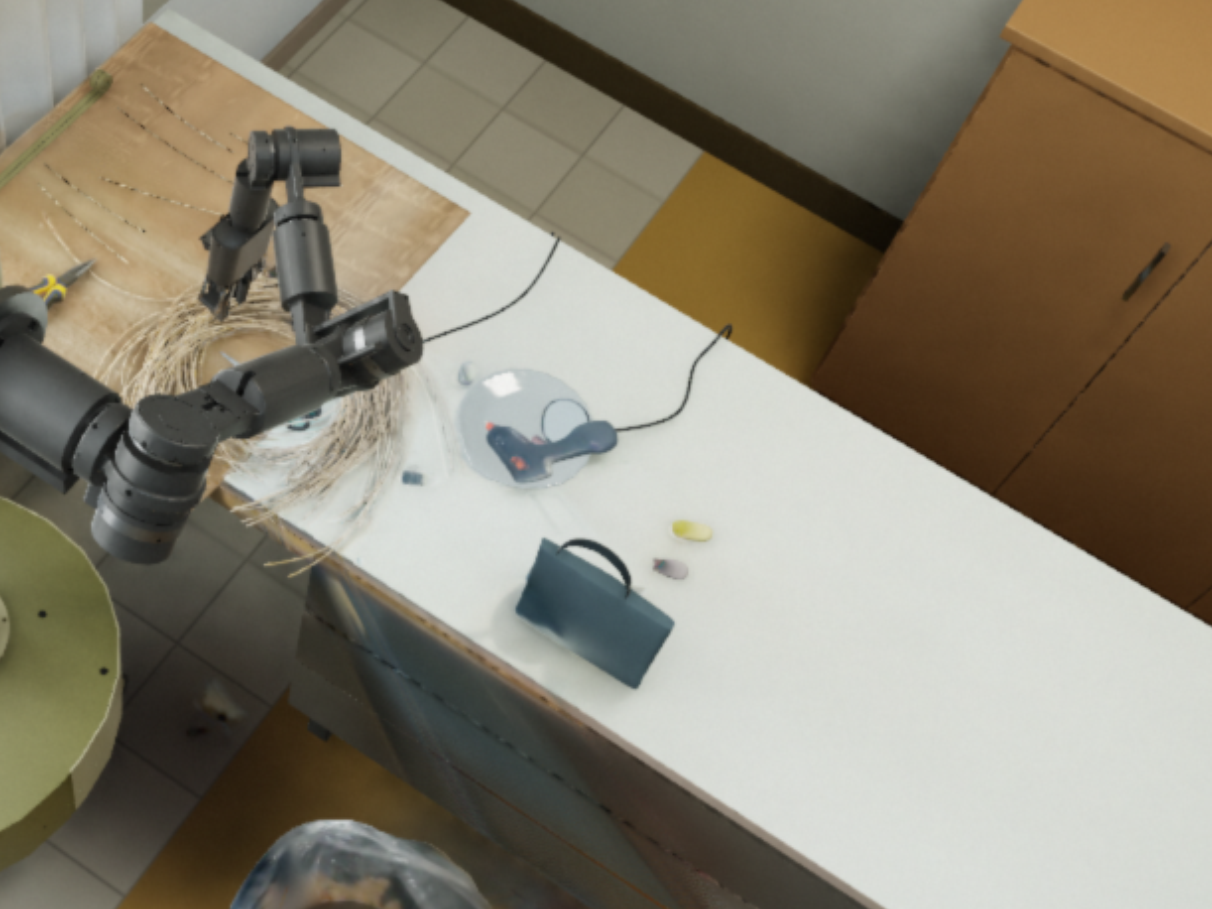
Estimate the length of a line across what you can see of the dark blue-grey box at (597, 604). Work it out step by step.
Actual span ≈ 18.4 cm
Edge pixels: (533, 565), (663, 644)
Apparent span = √((663 - 533)² + (644 - 565)²) = 152 px
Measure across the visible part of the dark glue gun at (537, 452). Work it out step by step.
Actual span ≈ 14.7 cm
Edge pixels: (496, 452), (603, 452)
Apparent span = 603 - 496 = 107 px
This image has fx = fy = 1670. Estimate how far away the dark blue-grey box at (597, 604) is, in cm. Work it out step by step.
Depth = focal length × actual span / apparent span = 1670 × 18.4 / 152 = 202.2 cm
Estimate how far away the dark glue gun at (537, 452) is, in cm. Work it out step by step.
Depth = focal length × actual span / apparent span = 1670 × 14.7 / 107 = 229.4 cm
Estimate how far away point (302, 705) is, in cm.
262.0
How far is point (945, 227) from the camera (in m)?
2.746
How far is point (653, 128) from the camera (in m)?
3.574
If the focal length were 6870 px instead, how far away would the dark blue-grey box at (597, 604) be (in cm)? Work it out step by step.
Depth = focal length × actual span / apparent span = 6870 × 18.4 / 152 = 831.6 cm
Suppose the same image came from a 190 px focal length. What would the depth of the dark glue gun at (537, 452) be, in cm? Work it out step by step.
Depth = focal length × actual span / apparent span = 190 × 14.7 / 107 = 26.1 cm
